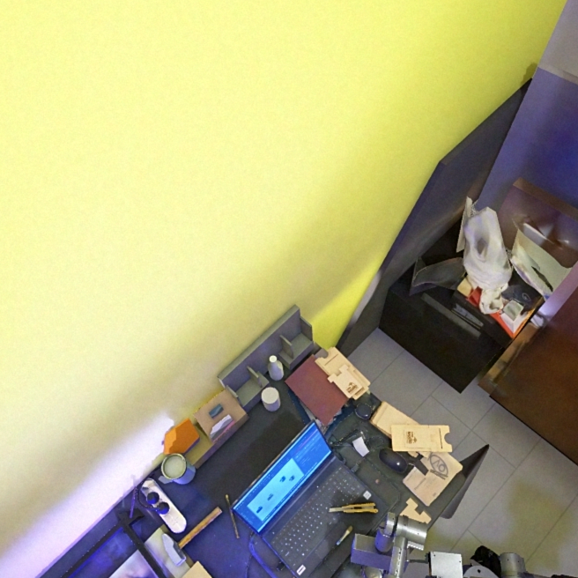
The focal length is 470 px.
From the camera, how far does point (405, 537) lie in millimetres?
1134

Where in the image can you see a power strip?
(149, 486)

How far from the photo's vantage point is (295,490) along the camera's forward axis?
1505mm

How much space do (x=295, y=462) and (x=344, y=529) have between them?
27.2 centimetres

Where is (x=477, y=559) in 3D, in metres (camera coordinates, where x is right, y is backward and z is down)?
(0.799, -1.946, 1.163)

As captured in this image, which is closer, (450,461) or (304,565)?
(304,565)

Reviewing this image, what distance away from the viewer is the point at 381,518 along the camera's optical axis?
148.1 centimetres

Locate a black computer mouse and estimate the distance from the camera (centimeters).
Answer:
(386, 456), 156.4 centimeters

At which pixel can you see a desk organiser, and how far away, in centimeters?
[292, 328], 167.2 centimeters

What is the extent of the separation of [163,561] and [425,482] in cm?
89.8

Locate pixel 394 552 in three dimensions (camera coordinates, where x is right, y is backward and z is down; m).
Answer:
(0.258, -1.118, 0.653)

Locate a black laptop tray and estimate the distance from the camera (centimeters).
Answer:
(264, 551), 145.1 centimeters

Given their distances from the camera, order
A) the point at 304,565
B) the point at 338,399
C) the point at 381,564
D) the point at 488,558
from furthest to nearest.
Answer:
the point at 488,558
the point at 338,399
the point at 304,565
the point at 381,564

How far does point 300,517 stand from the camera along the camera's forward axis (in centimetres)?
148.2

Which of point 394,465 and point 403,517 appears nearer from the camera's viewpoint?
point 403,517

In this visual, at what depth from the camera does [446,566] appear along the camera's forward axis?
1298 millimetres

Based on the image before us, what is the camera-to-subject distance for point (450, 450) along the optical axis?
1.549 meters

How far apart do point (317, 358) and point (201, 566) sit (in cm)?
80.0

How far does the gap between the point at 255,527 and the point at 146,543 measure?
0.383 metres

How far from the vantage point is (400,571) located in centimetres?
108.9

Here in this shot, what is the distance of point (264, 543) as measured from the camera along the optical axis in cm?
146.3
